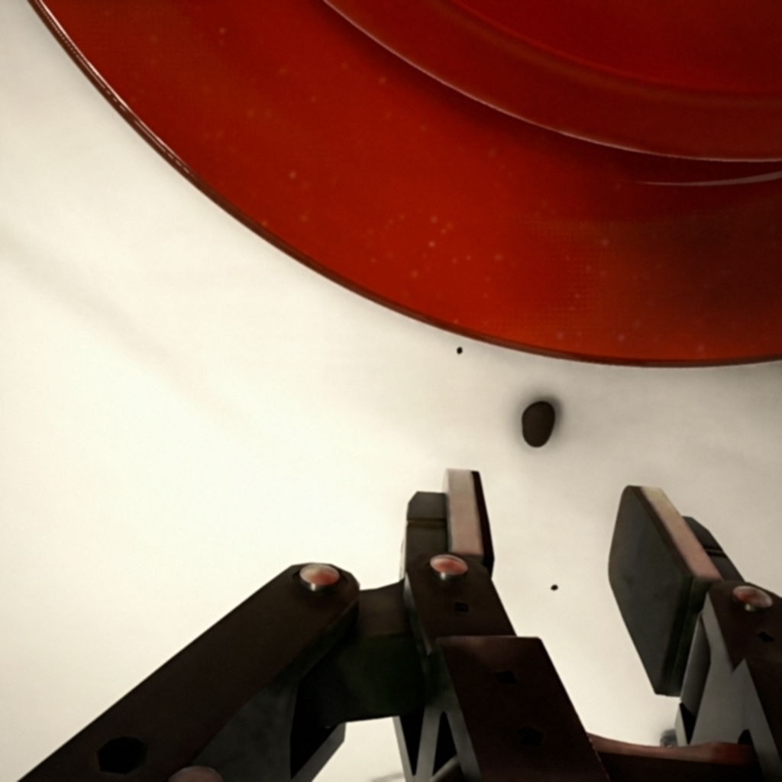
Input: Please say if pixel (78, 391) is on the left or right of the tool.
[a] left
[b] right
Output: a
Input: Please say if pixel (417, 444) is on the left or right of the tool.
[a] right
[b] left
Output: b
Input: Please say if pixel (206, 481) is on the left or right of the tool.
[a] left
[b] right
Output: a
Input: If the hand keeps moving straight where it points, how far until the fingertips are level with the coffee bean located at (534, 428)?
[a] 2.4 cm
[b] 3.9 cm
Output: b
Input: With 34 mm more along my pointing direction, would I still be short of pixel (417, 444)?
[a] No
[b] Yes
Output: b
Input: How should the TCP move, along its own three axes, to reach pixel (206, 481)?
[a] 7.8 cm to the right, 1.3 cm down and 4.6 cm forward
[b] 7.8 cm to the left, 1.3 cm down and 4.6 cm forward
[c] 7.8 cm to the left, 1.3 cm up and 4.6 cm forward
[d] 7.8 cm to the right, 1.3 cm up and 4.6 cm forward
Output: b
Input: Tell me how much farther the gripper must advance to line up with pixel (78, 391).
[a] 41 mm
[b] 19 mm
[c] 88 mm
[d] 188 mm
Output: a
